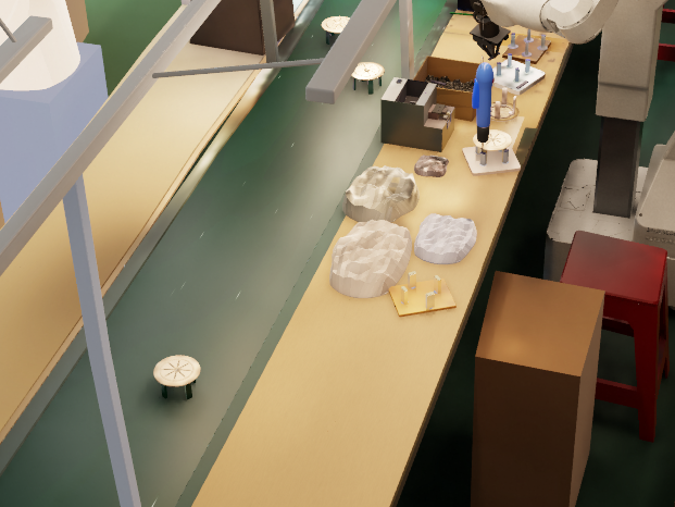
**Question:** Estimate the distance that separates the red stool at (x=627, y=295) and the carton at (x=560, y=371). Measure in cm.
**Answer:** 51 centimeters.

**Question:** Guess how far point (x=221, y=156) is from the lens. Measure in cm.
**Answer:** 432 centimeters.

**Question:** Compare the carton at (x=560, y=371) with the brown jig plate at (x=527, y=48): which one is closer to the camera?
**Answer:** The carton.

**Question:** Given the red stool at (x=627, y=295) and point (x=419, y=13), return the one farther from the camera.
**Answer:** Point (x=419, y=13).

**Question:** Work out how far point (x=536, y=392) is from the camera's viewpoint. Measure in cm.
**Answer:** 386 centimeters.

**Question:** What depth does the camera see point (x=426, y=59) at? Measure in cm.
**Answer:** 452 centimeters.

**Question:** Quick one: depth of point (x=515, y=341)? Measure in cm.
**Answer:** 389 centimeters.

